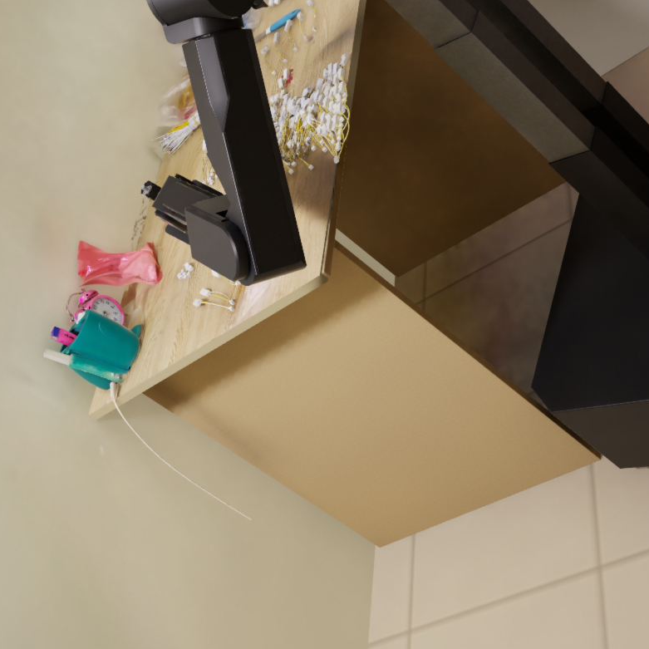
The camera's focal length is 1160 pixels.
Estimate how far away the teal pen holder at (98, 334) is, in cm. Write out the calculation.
True size: about 11.9 cm
Opposite edges: (84, 379), (114, 320)
Apparent size = sqrt((114 - 84)^2 + (379 - 320)^2) = 66 px
Distance from the camera = focal length * true size / apparent size = 1160 * 11.9 / 66 = 209.2 cm
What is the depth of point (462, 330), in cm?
277.3
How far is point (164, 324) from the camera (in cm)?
212.5
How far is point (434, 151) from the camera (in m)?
2.786
